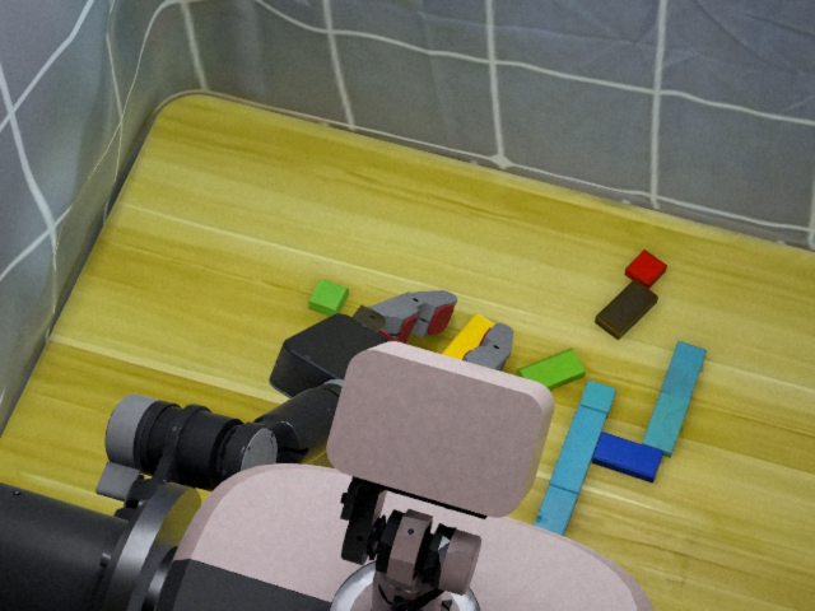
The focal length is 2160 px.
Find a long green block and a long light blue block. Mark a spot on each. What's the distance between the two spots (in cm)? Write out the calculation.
Long green block: pixel (553, 367), depth ≈ 202.3 cm
Long light blue block: pixel (576, 471), depth ≈ 196.5 cm
Offset across the image ≈ 9.5 cm
Depth offset = 202.3 − 196.5 = 5.8 cm
Distance = √(offset across the image² + depth offset²) = √(9.5² + 5.8²) = 11.1 cm
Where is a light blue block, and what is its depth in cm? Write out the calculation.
Pixel: (689, 367)
Edge pixels: (669, 365), (699, 375)
Apparent span = √((699 − 669)² + (375 − 365)²) = 32 px
Real span ≈ 2.9 cm
Depth = focal length × real span ÷ apparent span = 2160 × 2.9 ÷ 32 = 195.8 cm
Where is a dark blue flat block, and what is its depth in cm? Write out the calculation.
Pixel: (639, 457)
Edge pixels: (596, 447), (658, 467)
Apparent span = √((658 − 596)² + (467 − 447)²) = 65 px
Real span ≈ 5.9 cm
Depth = focal length × real span ÷ apparent span = 2160 × 5.9 ÷ 65 = 196.1 cm
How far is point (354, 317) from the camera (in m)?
1.90
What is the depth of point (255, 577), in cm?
129.0
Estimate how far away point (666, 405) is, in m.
2.00
